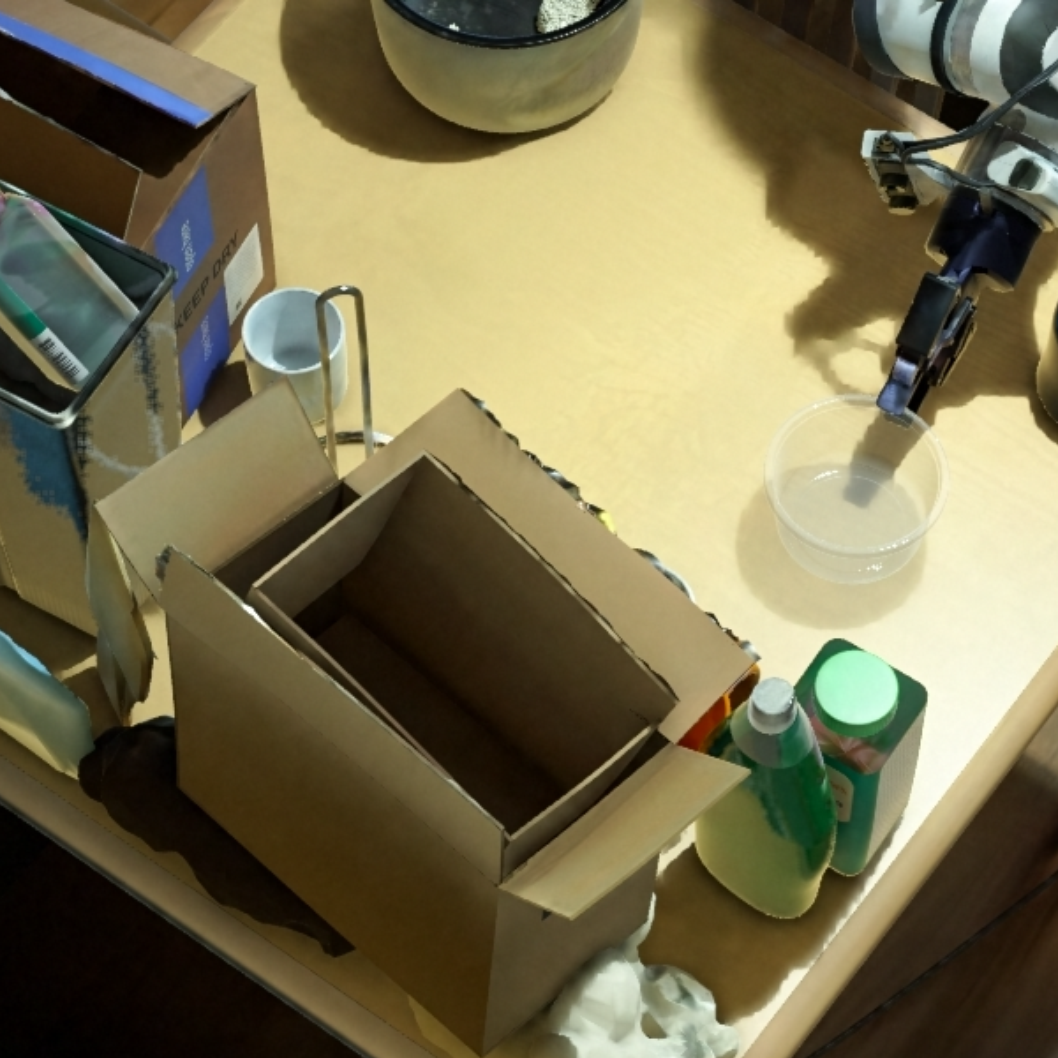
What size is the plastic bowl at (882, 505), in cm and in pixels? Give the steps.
Physical size ≈ 14.1 cm
Edge pixels: (786, 551), (920, 417)
Apparent size = √((920 − 786)² + (551 − 417)²) = 190 px
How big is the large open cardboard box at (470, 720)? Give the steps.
Physical size ≈ 43.4 cm
Edge pixels: (172, 450), (653, 885)
Apparent size = √((653 − 172)² + (885 − 450)²) = 649 px
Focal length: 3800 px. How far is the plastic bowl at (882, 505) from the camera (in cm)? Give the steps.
Depth = focal length × physical size / apparent size = 3800 × 14.1 / 190 = 282.0 cm
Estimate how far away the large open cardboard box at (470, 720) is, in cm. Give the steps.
Depth = focal length × physical size / apparent size = 3800 × 43.4 / 649 = 254.1 cm
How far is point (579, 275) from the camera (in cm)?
299.8
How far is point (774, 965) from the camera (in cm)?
272.9
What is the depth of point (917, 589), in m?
2.871
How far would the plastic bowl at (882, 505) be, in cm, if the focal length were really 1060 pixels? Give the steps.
Depth = focal length × physical size / apparent size = 1060 × 14.1 / 190 = 78.7 cm
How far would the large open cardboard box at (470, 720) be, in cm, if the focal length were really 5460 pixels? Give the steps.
Depth = focal length × physical size / apparent size = 5460 × 43.4 / 649 = 365.1 cm
